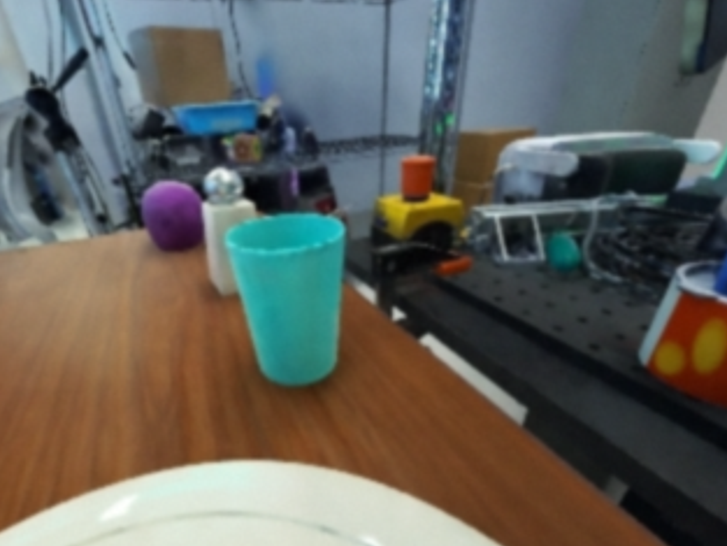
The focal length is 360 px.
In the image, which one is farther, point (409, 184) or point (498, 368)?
point (409, 184)

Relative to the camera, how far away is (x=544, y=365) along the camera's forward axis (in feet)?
0.822

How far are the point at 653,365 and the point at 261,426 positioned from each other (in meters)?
0.220

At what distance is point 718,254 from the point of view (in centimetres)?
31.0

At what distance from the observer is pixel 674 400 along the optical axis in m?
0.208

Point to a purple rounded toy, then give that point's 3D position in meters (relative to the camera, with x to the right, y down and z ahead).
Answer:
[168, 228], at (-0.175, -0.036, 0.300)

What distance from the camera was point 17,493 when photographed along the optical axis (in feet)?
0.325

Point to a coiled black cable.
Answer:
[663,249]

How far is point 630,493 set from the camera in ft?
2.427

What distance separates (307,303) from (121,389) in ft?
0.333

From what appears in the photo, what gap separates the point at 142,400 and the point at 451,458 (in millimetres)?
130

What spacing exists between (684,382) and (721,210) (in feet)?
0.509

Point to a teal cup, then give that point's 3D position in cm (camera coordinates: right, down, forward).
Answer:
(291, 333), at (-3.1, 2.6, 14.0)

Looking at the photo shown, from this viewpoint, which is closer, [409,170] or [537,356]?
[537,356]

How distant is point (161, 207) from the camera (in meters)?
0.294

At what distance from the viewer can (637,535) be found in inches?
4.19

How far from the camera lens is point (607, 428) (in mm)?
202

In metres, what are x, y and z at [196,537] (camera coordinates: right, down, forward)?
(-0.023, 0.036, 0.042)

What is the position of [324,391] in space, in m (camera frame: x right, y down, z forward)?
(-0.020, 0.054, 0.154)

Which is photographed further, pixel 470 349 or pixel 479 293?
pixel 479 293
